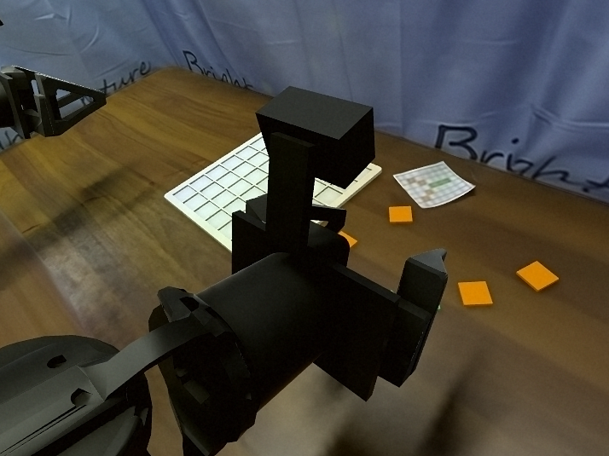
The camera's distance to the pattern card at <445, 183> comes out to 0.486 meters.
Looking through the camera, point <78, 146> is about 0.727 meters away.
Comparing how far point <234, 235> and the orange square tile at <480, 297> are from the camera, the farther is the orange square tile at <480, 297>.
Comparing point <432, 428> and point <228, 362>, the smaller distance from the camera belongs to point <228, 362>.
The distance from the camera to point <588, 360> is 0.315 meters.
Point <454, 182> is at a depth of 0.483 meters.
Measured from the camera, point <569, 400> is 0.297 meters away.
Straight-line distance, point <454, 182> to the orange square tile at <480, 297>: 0.172 meters.
